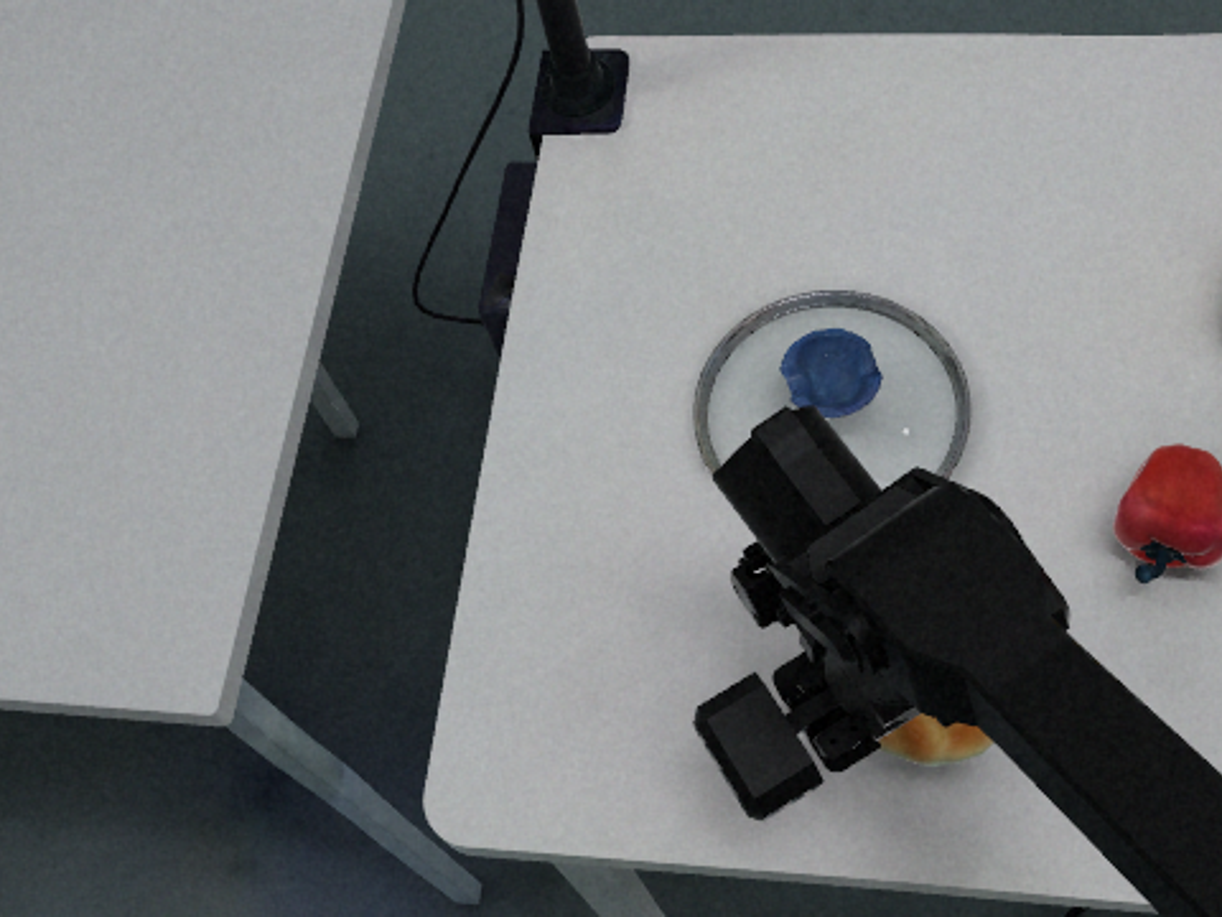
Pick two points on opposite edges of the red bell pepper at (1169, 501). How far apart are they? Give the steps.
True size ≈ 6.8 cm
Endpoints: (1148, 457), (1200, 567)
Size in pixels = sqrt((1200 - 1148)^2 + (567 - 457)^2) = 122 px
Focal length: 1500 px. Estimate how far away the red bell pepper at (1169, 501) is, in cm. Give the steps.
Depth = focal length * true size / size in pixels = 1500 * 6.8 / 122 = 83.6 cm
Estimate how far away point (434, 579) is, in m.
1.767
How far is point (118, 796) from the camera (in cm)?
169.8
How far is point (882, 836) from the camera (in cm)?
83.0
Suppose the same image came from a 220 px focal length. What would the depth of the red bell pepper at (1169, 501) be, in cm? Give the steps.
Depth = focal length * true size / size in pixels = 220 * 6.8 / 122 = 12.3 cm
